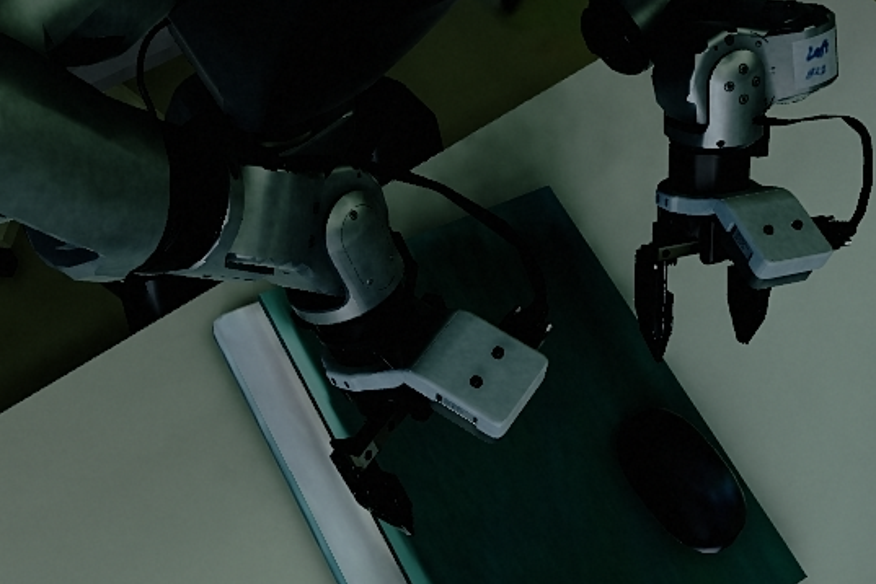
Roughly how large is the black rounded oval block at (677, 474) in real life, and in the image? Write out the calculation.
Physical size ≈ 10.4 cm
Endpoints: (634, 416), (730, 544)
Size in the image = √((730 - 634)² + (544 - 416)²) = 160 px
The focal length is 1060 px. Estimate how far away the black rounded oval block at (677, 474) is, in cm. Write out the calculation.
Distance from the camera = focal length × physical size / size in the image = 1060 × 10.4 / 160 = 68.9 cm
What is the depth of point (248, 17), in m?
0.59
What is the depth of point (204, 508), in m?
0.68
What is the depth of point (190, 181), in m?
0.41
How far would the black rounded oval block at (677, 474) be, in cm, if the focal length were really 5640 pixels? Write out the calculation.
Distance from the camera = focal length × physical size / size in the image = 5640 × 10.4 / 160 = 366.6 cm
